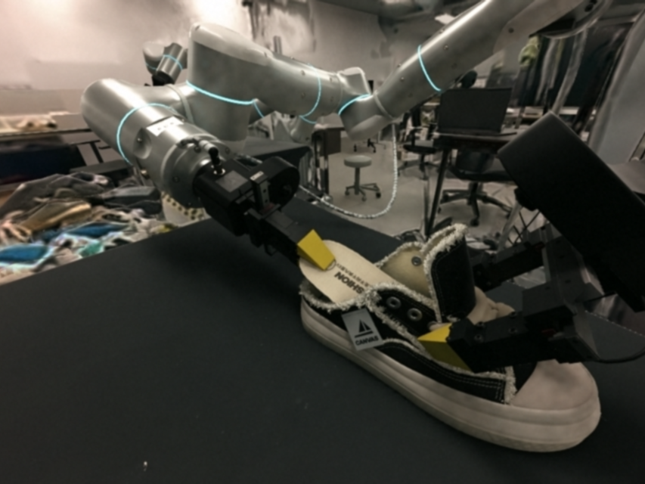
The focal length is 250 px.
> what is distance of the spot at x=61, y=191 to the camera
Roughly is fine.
0.87 m
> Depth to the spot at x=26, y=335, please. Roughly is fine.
0.31 m
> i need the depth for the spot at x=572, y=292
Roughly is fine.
0.12 m
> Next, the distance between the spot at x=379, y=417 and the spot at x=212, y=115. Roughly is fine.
0.45 m
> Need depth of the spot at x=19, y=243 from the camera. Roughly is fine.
0.75 m
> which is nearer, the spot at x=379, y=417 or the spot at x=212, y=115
The spot at x=379, y=417
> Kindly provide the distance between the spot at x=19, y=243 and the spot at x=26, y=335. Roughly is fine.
0.69 m
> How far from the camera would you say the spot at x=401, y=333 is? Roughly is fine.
0.21 m
